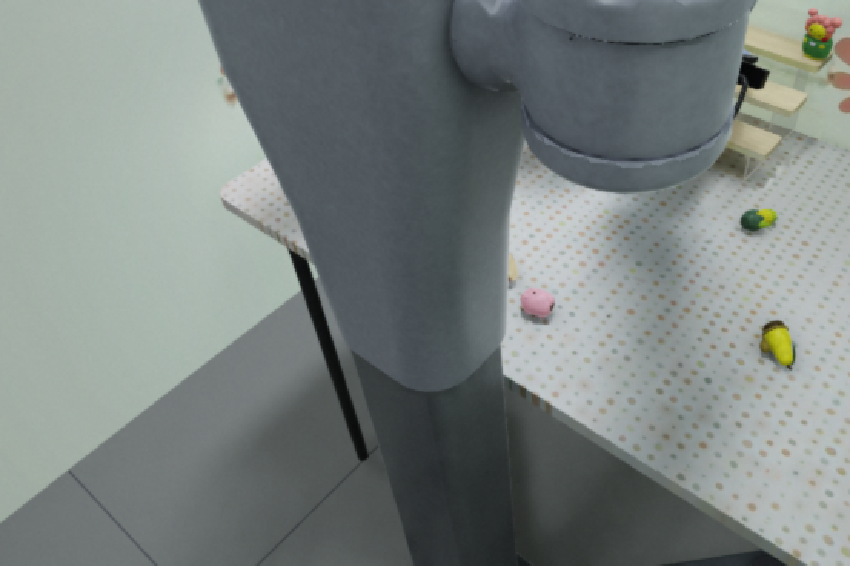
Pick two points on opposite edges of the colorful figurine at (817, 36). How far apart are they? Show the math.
Physical size ≈ 6.1 cm
Opposite edges: (810, 58), (826, 15)
Size in pixels = √((826 − 810)² + (58 − 15)²) = 46 px
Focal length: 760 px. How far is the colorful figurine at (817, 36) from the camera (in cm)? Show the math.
Distance from the camera = focal length × physical size / size in pixels = 760 × 6.1 / 46 = 100.8 cm
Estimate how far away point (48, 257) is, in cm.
99.6
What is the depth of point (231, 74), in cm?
51.8
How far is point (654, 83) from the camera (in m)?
0.34
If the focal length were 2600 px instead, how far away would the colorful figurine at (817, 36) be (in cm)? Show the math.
Distance from the camera = focal length × physical size / size in pixels = 2600 × 6.1 / 46 = 344.8 cm
